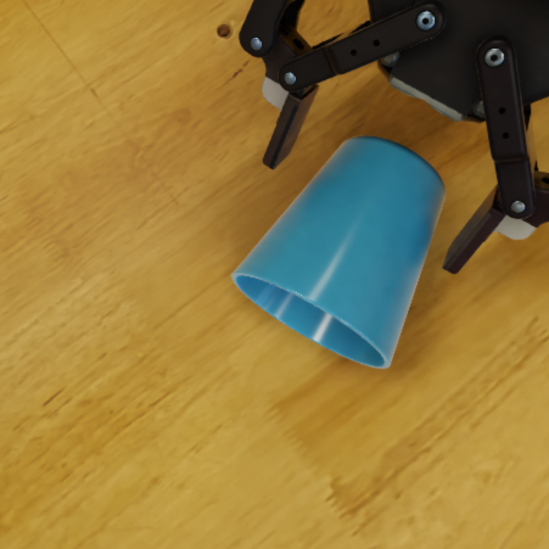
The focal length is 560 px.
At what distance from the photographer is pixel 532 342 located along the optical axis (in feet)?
0.917

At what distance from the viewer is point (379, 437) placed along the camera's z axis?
27.7cm

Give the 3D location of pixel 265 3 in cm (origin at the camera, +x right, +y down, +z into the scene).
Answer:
(-0.3, -10.1, 20.1)

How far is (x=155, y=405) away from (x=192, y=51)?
7.51 inches

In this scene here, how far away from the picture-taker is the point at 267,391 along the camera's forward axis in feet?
0.924

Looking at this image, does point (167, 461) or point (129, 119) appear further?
point (129, 119)

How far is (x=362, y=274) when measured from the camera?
0.707ft

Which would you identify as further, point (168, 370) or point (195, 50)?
point (195, 50)

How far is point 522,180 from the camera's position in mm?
200

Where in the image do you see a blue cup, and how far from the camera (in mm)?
(364, 276), 216 mm

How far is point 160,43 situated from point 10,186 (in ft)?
0.374

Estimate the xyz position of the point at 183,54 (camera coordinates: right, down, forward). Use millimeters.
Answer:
(-51, -123, 305)

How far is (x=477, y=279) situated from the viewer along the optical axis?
0.284 meters

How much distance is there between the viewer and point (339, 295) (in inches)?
8.30

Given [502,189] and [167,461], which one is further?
[167,461]

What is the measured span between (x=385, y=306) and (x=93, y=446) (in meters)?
0.162

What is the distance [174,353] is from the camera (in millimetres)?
285

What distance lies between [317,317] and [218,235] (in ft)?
0.217
